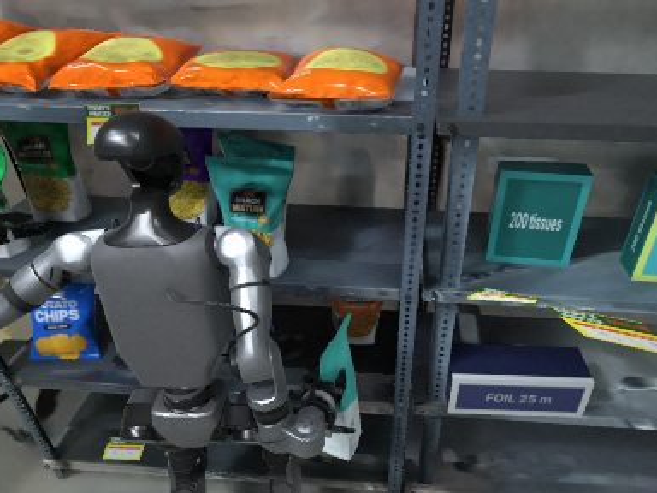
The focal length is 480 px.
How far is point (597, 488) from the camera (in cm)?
145.6
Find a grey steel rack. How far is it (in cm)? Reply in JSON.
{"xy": [425, 5], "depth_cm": 74.3}
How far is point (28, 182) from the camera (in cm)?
122.2
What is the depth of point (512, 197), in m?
1.05
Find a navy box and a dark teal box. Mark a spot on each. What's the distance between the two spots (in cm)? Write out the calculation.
Navy box: pixel (498, 367), depth ≈ 119.0 cm
Dark teal box: pixel (538, 194), depth ≈ 103.5 cm
Gap across the image ≈ 41.7 cm
Depth gap = 119.0 - 103.5 = 15.5 cm
Total distance = sqrt(gap across the image^2 + depth gap^2) = sqrt(41.7^2 + 15.5^2) = 44.5 cm
